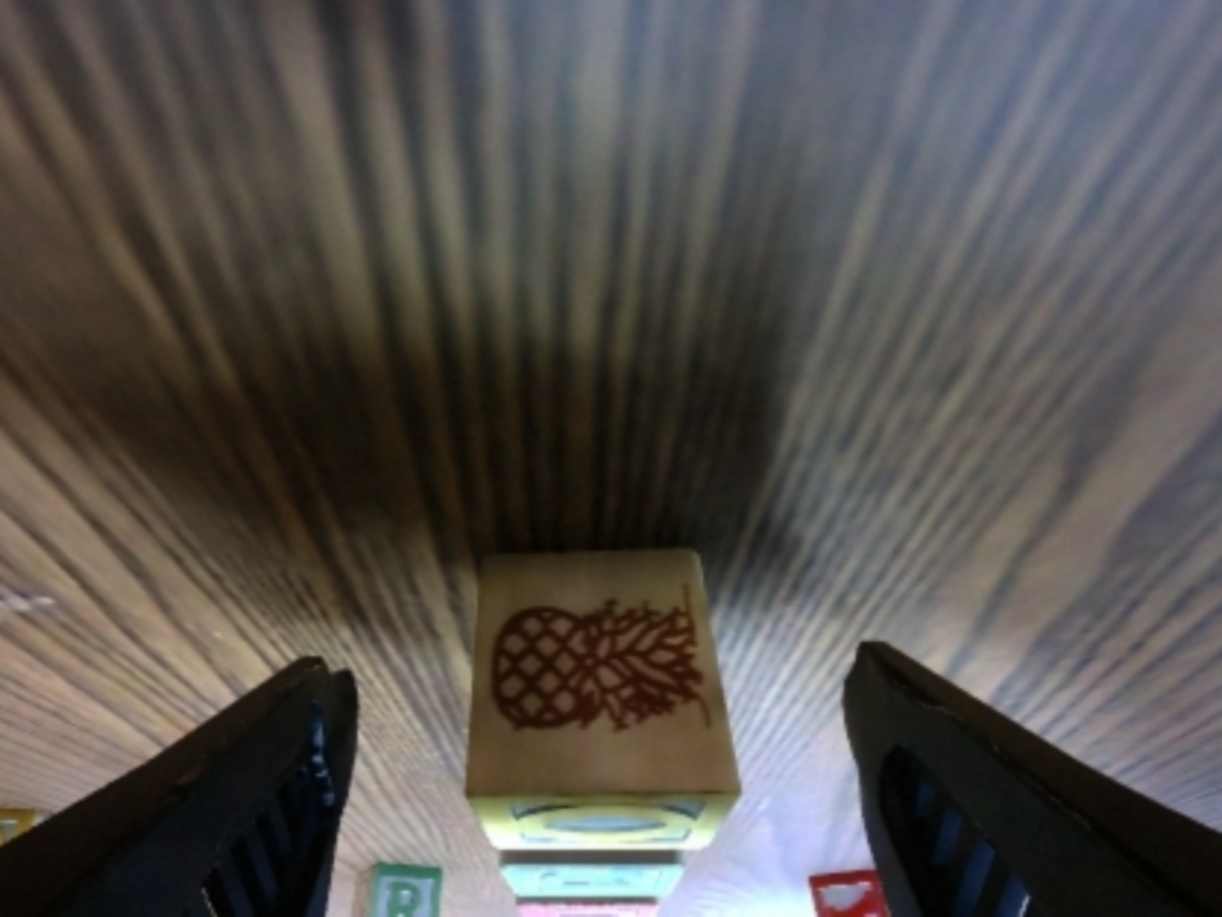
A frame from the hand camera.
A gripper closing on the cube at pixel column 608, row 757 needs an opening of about 0.029 m.
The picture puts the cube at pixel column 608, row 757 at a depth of 0.071 m.
